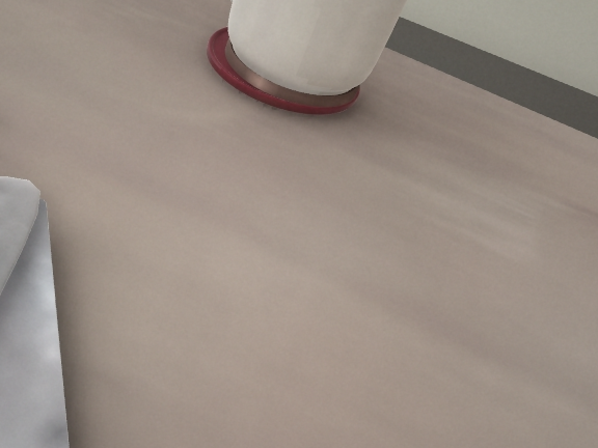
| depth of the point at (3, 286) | 0.171 meters |
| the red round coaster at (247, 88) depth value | 0.324 meters |
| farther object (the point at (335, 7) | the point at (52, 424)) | the point at (335, 7) |
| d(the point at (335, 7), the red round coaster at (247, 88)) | 0.061 meters |
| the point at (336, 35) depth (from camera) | 0.301 meters |
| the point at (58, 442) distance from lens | 0.148 meters |
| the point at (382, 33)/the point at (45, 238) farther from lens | the point at (382, 33) |
